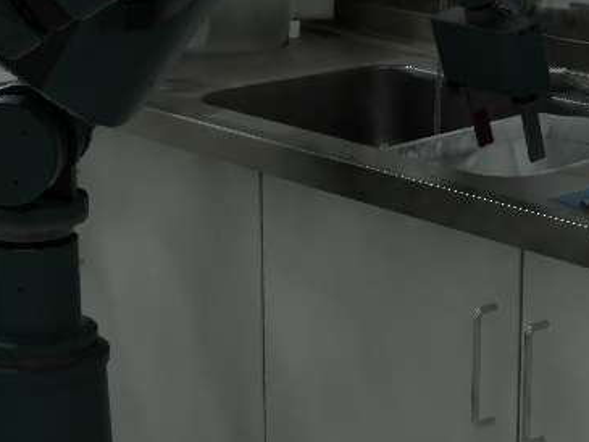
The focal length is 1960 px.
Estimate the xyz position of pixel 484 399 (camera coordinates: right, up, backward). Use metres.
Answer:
(0.192, -0.180, -1.963)

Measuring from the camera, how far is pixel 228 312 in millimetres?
2283

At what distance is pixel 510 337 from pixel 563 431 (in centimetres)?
10.7

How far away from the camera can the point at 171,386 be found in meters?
2.404

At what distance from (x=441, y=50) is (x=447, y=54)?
0.039 feet

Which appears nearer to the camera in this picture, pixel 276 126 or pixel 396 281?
pixel 396 281

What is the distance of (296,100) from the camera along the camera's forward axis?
8.168 feet

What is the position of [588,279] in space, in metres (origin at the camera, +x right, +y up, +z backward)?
(0.275, -0.055, -1.823)

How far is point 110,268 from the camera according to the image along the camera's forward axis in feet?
8.088

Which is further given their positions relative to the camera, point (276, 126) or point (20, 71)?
point (276, 126)

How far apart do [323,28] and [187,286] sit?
610mm

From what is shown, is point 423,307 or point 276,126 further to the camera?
point 276,126

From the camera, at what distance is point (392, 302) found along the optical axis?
80.64 inches

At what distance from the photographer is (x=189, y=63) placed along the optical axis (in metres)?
2.584

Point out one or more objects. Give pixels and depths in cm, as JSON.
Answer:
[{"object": "steel sink bowl", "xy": [339, 95], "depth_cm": 253.5}]

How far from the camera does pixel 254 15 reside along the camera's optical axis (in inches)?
104.17

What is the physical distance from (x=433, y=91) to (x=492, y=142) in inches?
9.94

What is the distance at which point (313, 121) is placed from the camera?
2.514 meters
